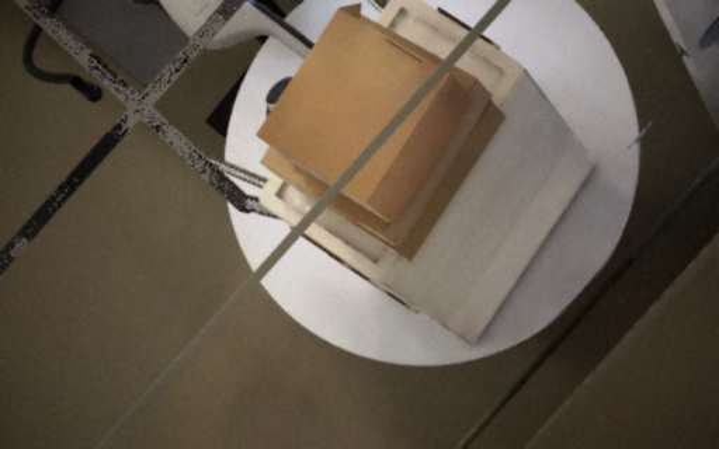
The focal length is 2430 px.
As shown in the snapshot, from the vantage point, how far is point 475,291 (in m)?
4.931

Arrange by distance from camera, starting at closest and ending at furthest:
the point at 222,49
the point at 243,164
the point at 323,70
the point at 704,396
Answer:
the point at 323,70
the point at 243,164
the point at 704,396
the point at 222,49

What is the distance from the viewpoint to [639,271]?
19.144 feet

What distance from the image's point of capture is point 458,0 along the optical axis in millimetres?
5308

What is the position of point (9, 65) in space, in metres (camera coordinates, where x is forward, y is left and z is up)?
(6.344, 0.913, 0.415)

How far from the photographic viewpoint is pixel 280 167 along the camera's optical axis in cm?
424.0

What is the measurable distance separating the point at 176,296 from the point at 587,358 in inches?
41.57

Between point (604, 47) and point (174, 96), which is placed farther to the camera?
point (174, 96)

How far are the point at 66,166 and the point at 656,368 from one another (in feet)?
5.276

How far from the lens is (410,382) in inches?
233.30

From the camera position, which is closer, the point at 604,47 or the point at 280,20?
the point at 280,20

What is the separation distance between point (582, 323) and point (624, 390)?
7.58 inches

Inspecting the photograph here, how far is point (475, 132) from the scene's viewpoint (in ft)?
14.067

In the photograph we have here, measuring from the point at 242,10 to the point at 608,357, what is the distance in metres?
1.563

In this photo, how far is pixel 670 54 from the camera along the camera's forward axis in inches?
232.75

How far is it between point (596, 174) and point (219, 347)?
4.284ft

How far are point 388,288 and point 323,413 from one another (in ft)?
5.158

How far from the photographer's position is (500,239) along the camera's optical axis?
4.868m

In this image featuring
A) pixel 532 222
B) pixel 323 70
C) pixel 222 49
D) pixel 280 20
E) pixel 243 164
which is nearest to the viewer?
pixel 323 70

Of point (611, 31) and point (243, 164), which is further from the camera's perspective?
point (611, 31)

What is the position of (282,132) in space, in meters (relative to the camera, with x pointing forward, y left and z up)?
(4.083, 0.128, 0.154)

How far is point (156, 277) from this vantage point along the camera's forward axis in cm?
613.8

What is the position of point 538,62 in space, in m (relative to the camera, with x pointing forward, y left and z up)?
(5.238, -0.385, 0.349)
